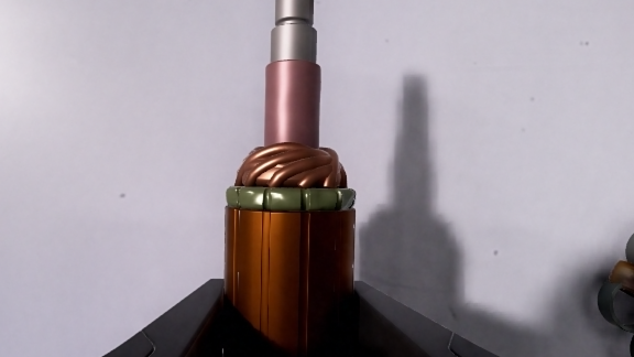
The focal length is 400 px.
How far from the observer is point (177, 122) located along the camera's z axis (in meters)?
0.152

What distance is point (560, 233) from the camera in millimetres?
174

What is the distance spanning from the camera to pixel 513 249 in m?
0.171

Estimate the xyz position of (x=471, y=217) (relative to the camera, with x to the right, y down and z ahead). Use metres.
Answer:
(0.061, 0.016, 0.169)

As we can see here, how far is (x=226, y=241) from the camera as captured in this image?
0.302 ft

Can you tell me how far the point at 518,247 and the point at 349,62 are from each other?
0.101 metres

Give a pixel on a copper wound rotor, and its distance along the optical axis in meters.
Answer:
(280,227), 0.083 meters

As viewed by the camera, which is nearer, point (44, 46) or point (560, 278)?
point (44, 46)

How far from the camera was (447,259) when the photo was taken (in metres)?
0.167

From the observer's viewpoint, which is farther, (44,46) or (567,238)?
(567,238)

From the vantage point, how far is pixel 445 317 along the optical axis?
168 millimetres

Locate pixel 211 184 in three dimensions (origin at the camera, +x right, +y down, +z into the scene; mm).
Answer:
(-42, 3, 154)

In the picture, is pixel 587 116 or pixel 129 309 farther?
pixel 587 116

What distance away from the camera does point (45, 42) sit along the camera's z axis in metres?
0.145

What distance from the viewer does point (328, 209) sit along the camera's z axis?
87mm

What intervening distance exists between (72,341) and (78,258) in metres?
0.033

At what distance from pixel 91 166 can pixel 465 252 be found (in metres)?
0.152

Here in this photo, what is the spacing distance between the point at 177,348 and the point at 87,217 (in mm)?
108
